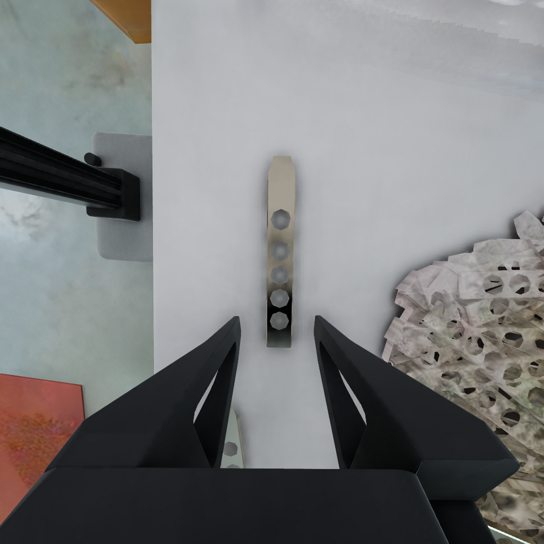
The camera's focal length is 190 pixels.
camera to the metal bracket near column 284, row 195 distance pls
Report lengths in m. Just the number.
0.113
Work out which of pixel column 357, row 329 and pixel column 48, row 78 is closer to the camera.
pixel column 357, row 329
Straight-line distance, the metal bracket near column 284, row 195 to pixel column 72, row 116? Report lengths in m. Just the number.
1.323
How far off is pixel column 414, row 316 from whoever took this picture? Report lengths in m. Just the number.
0.124
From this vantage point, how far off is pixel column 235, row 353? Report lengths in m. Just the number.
0.102
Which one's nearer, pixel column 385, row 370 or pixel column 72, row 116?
pixel column 385, row 370
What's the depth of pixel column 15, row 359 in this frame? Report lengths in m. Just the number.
1.011
